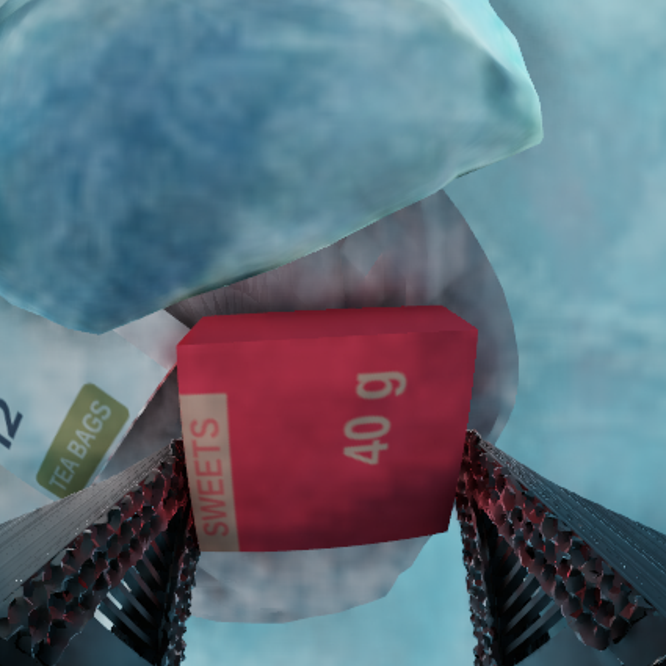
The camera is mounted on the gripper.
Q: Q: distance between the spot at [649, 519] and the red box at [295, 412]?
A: Estimated: 10.0 cm.
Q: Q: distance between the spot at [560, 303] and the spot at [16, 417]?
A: Estimated: 16.5 cm.
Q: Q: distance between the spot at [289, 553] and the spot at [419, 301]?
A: Estimated: 10.3 cm.
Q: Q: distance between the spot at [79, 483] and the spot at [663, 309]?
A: Estimated: 15.9 cm.
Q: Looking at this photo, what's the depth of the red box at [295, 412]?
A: Roughly 7.3 cm.
